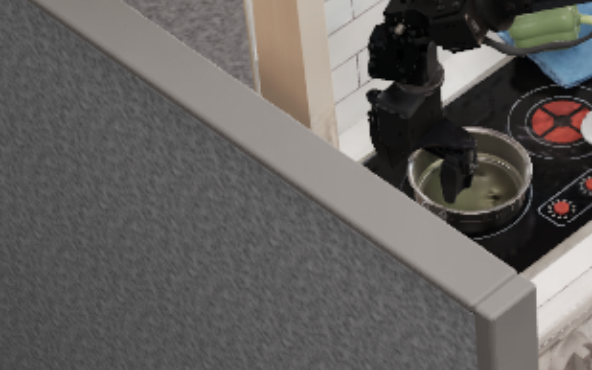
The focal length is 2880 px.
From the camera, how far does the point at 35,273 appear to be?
8.005 ft

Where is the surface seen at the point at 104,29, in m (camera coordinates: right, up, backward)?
(-0.140, 0.114, -2.111)

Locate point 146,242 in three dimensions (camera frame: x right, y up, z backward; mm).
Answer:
(-116, -45, -2230)

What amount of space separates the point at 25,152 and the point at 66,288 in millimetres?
147

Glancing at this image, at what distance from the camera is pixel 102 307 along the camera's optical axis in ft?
7.771

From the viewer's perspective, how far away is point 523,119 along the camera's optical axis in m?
2.392

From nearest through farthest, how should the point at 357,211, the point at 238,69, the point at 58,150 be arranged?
1. the point at 357,211
2. the point at 58,150
3. the point at 238,69

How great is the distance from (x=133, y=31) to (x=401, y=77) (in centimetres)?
20.9

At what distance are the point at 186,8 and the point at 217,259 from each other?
1400mm

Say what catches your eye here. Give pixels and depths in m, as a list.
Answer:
- oven knob (571, 357): 2.267 m

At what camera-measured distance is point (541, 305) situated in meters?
2.216

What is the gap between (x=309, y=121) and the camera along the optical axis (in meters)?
2.247

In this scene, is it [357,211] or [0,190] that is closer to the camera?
[357,211]

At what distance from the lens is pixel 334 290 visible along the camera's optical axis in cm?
202.8

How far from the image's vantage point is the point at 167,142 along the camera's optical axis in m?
2.106

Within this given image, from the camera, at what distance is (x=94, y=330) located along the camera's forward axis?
2.408 m

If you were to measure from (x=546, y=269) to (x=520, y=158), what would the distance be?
0.104 meters

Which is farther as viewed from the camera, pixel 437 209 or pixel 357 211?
pixel 437 209
